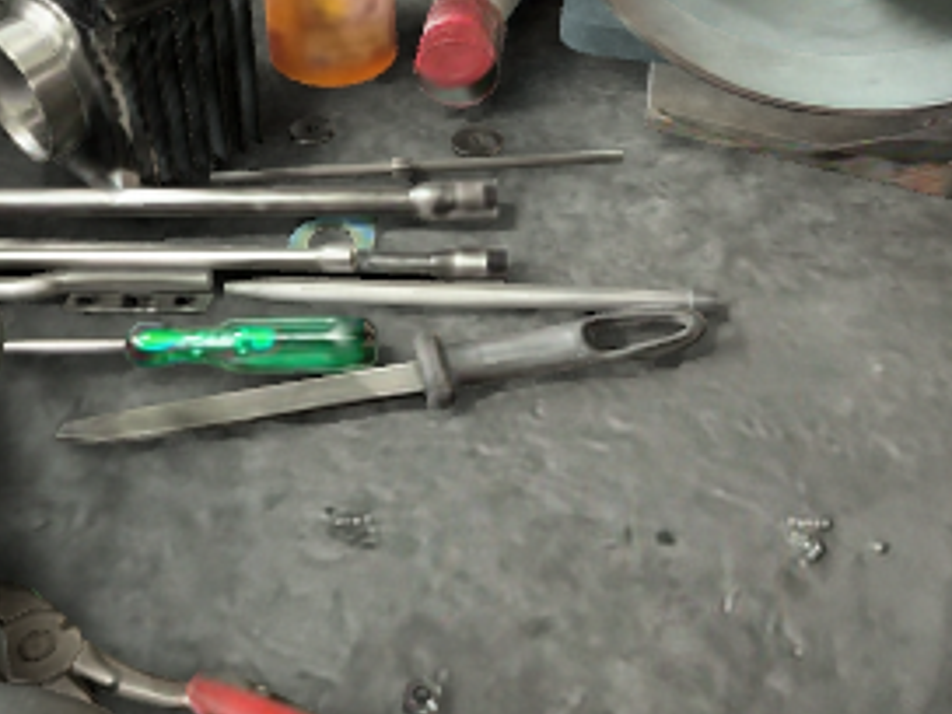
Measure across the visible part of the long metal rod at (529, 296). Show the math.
Real size ≈ 18.1 cm
Edges: (224, 288), (717, 302)
Size in pixels = √((717 − 224)² + (302 − 288)²) = 493 px
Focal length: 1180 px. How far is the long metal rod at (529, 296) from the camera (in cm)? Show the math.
Distance from the camera = focal length × real size / size in pixels = 1180 × 18.1 / 493 = 43.3 cm
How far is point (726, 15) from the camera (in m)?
0.420
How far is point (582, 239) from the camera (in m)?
0.471
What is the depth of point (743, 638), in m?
0.348
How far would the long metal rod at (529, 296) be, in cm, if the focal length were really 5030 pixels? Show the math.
Distance from the camera = focal length × real size / size in pixels = 5030 × 18.1 / 493 = 184.7 cm
